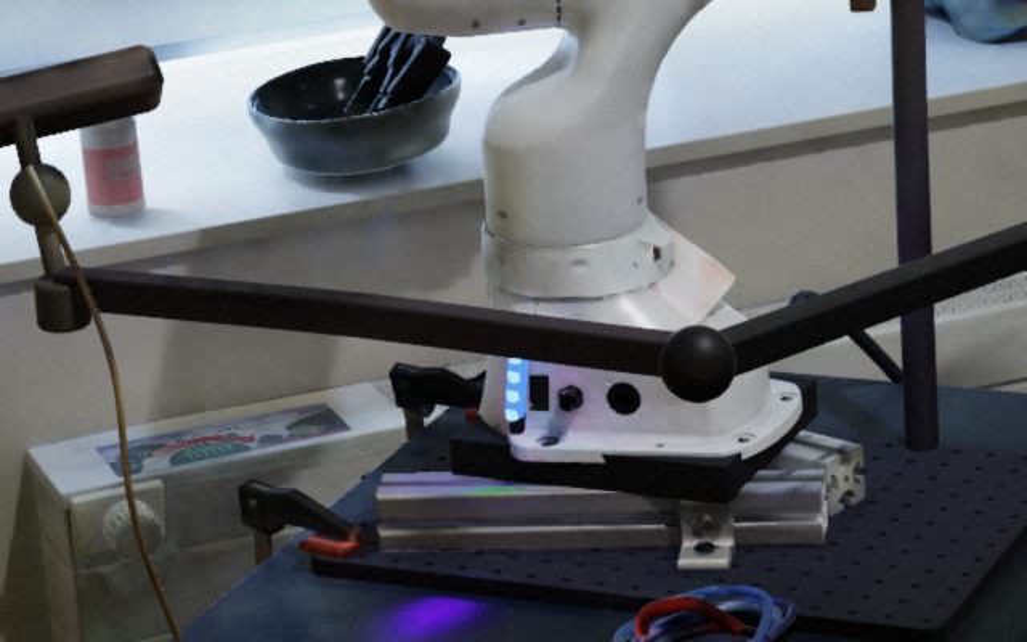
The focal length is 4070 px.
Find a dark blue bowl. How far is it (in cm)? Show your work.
Position in the image: (320, 97)
Endpoints: (249, 115), (450, 115)
Apparent span = 450 - 249 = 201 px
True span ≈ 17.4 cm
Depth = focal length × true span / apparent span = 4070 × 17.4 / 201 = 352.3 cm
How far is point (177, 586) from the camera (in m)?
3.370
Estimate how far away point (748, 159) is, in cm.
358.7
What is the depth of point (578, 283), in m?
2.734
